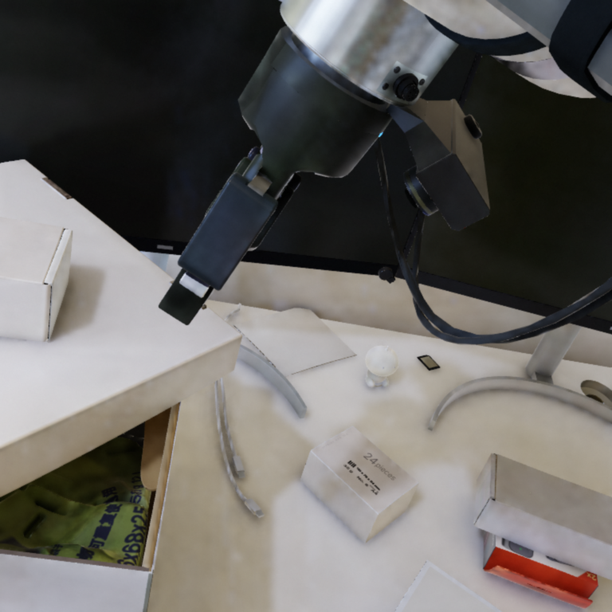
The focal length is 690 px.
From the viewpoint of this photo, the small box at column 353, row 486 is 31.0 in away.
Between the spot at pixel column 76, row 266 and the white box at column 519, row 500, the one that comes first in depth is the spot at pixel column 76, row 266.
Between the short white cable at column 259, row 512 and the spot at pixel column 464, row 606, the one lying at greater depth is the short white cable at column 259, row 512.
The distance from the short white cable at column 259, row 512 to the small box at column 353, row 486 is 4.3 in.
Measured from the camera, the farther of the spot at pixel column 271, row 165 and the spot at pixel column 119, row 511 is the spot at pixel column 119, row 511.
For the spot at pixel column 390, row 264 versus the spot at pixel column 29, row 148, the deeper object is the spot at pixel column 390, row 264.
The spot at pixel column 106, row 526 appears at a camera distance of 20.5 in.
